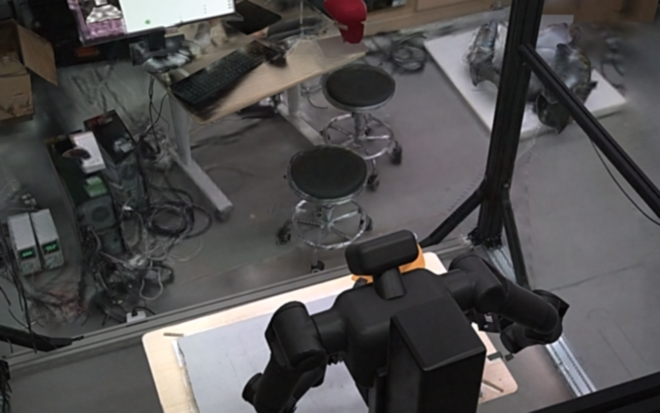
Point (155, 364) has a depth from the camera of 3.0 m.
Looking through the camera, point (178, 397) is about 2.9 m away.
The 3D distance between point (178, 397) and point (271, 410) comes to 0.6 m.
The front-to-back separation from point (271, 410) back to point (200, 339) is 0.7 m.
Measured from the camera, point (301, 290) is 3.2 m away.
